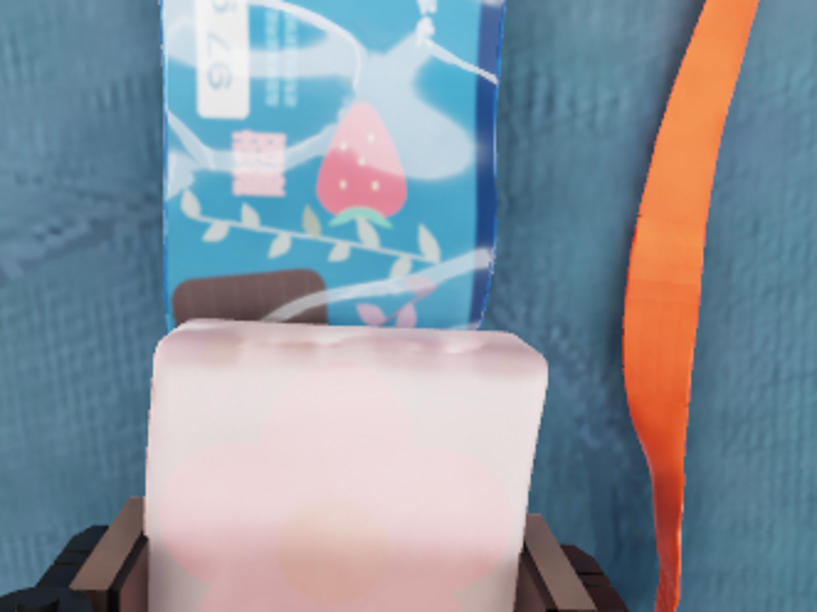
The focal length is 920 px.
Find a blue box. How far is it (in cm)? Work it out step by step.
Pixel: (378, 104)
Edges: (163, 104), (495, 104)
Span in pixels = 495 - 163 = 332 px
Physical span ~ 5.3 cm
Distance from the camera = focal length * physical span / span in pixels = 920 * 5.3 / 332 = 14.7 cm
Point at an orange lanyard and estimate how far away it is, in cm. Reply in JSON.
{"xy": [657, 324], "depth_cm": 18.8}
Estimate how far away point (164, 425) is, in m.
0.129
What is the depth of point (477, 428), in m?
0.129
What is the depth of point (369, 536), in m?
0.131
